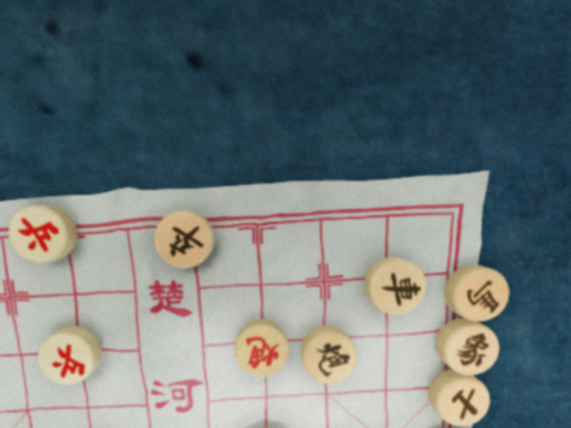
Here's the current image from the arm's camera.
How far is point (x=37, y=324) from where the picture was taken?

Close to 5.2 in.

distance camera point (x=223, y=221)

Roughly 5.5 in.

From where this photo was taken, how far away is point (x=130, y=227)?

Somewhere near 5.3 in.

What depth would a depth sensor at the camera report for point (x=212, y=408)?

Roughly 5.5 in.

